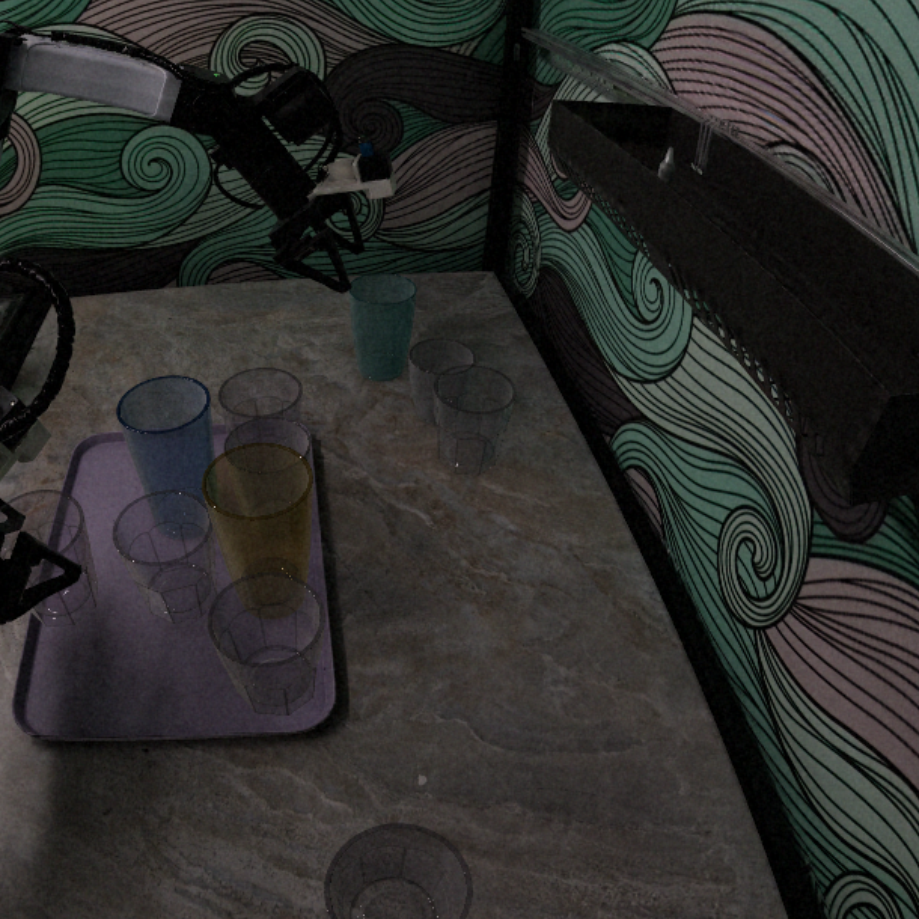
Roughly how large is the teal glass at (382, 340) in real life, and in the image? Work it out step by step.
Actual size: about 13.2 cm
Edge pixels: (382, 273), (382, 381)
Size in the image = 381 - 273 = 108 px
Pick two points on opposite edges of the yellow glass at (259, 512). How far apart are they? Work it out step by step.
Actual size: about 7.7 cm
Edge pixels: (207, 511), (311, 513)
Size in the image = sqrt((311 - 207)^2 + (513 - 511)^2) = 104 px
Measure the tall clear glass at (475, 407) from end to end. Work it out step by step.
Actual size: about 11.5 cm
Edge pixels: (475, 364), (475, 474)
Size in the image = 474 - 364 = 110 px
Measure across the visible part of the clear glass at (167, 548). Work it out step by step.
Actual size: about 11.2 cm
Edge pixels: (150, 493), (189, 619)
Size in the image = sqrt((189 - 150)^2 + (619 - 493)^2) = 132 px
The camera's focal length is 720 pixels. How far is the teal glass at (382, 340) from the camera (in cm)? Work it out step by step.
Distance = focal length * actual size / size in the image = 720 * 13.2 / 108 = 88.0 cm
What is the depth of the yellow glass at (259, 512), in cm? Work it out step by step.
Distance = focal length * actual size / size in the image = 720 * 7.7 / 104 = 53.3 cm
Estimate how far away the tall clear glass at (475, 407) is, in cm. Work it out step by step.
Distance = focal length * actual size / size in the image = 720 * 11.5 / 110 = 75.3 cm
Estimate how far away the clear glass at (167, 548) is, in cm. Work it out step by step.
Distance = focal length * actual size / size in the image = 720 * 11.2 / 132 = 61.1 cm
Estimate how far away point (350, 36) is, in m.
0.91
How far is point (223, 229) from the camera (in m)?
1.08
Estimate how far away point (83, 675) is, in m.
0.55
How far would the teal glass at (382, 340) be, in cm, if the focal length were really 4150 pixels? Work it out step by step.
Distance = focal length * actual size / size in the image = 4150 * 13.2 / 108 = 507.2 cm
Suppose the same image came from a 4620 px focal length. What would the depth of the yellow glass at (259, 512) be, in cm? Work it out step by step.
Distance = focal length * actual size / size in the image = 4620 * 7.7 / 104 = 342.1 cm
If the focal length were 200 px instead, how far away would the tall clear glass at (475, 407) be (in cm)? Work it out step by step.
Distance = focal length * actual size / size in the image = 200 * 11.5 / 110 = 20.9 cm
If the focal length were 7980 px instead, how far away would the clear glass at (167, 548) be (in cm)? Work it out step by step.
Distance = focal length * actual size / size in the image = 7980 * 11.2 / 132 = 677.1 cm
